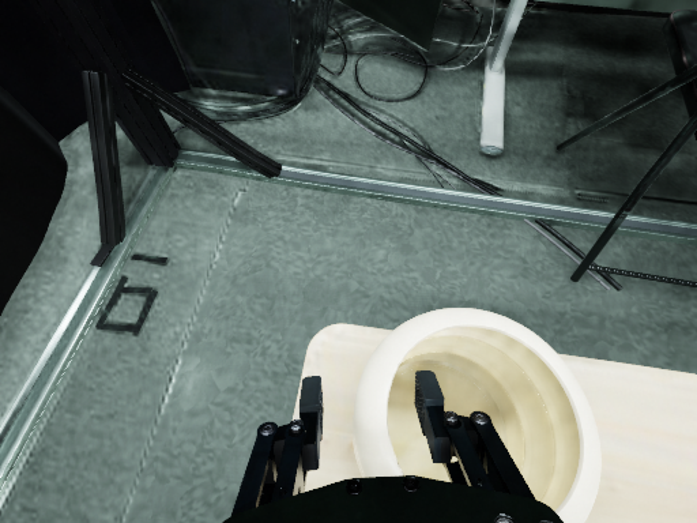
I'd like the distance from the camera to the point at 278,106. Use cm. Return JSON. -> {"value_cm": 122.6}
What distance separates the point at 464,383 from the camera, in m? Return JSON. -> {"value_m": 0.246}
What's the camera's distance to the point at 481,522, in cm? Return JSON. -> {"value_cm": 9.5}
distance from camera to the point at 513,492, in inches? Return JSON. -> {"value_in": 4.2}
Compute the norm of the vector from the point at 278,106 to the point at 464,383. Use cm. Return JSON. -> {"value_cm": 118.6}
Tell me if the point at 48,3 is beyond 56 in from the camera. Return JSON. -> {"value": false}
